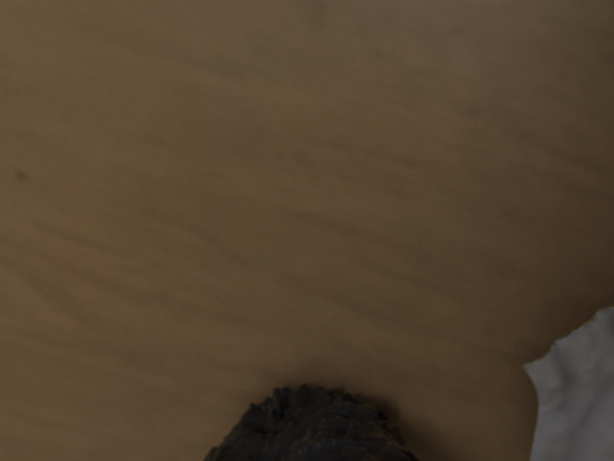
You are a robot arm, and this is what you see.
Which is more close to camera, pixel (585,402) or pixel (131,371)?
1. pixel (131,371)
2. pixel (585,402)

2

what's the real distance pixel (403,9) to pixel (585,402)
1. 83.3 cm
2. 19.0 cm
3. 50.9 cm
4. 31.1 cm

2

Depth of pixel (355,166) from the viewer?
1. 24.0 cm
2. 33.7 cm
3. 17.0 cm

2

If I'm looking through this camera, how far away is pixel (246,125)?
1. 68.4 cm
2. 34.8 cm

2

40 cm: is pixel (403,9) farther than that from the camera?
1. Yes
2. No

2

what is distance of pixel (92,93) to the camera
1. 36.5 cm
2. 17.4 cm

1

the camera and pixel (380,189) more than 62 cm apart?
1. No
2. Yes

1

